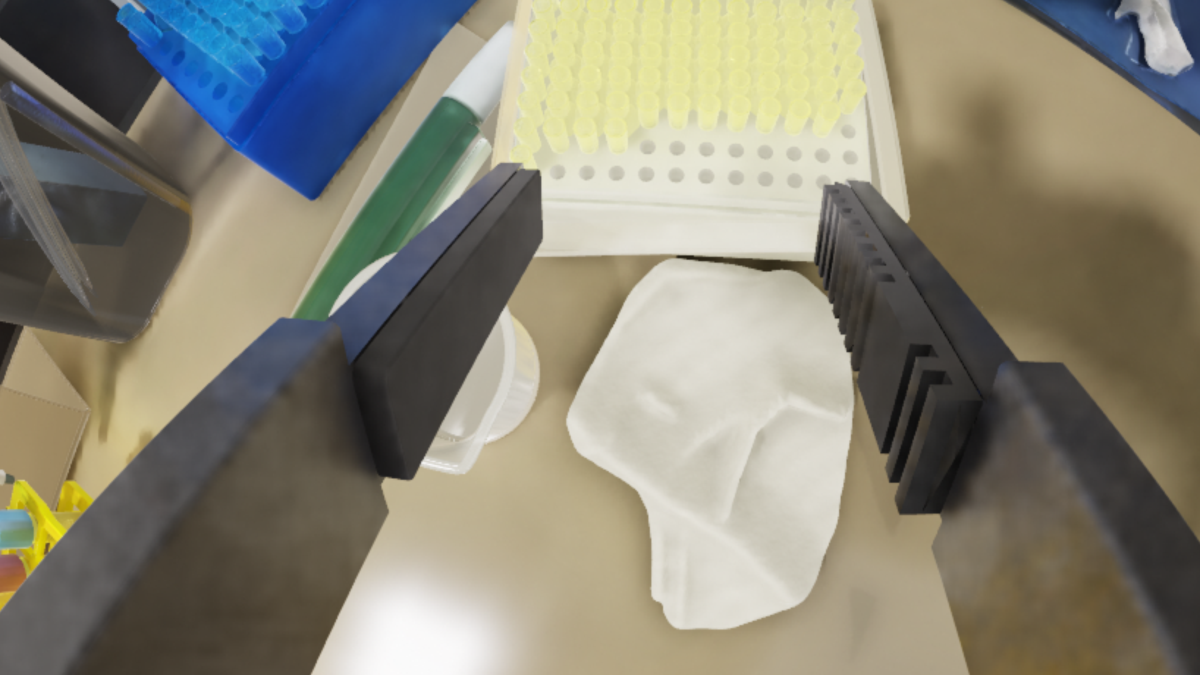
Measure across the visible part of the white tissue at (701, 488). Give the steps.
Actual size ≈ 13.3 cm
Edge pixels: (686, 629), (726, 264)
Size in the image = √((726 − 686)² + (629 − 264)²) = 367 px
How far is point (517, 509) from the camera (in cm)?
22.9
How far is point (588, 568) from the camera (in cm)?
22.4
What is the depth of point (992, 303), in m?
0.244
